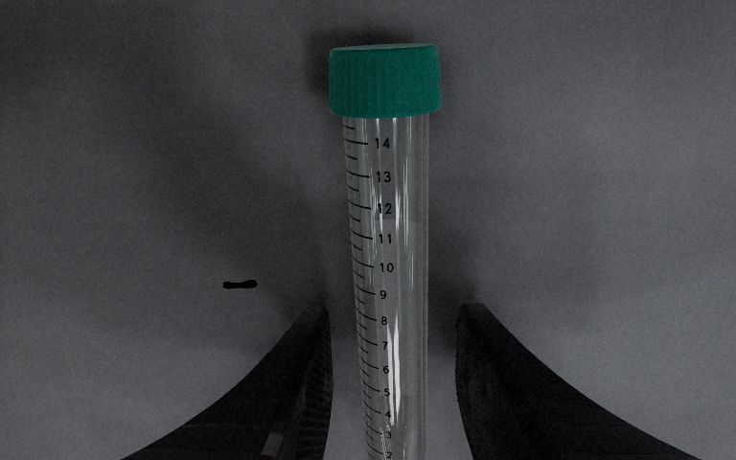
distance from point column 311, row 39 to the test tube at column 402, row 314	59 mm
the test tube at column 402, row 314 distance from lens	104 mm
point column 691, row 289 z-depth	121 mm
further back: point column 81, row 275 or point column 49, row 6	Point column 81, row 275
